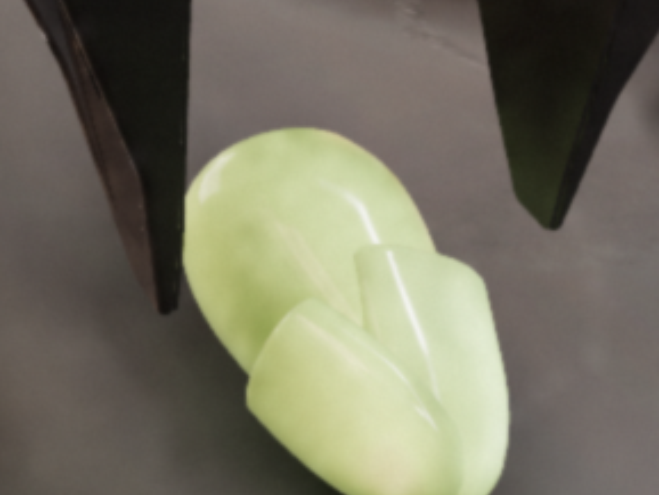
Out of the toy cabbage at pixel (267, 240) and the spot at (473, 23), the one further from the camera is the spot at (473, 23).
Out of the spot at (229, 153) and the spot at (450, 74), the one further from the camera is the spot at (450, 74).
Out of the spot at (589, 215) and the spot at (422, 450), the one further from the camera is the spot at (589, 215).
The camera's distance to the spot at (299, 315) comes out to 0.29 m.
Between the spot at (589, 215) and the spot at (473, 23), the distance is 0.09 m.
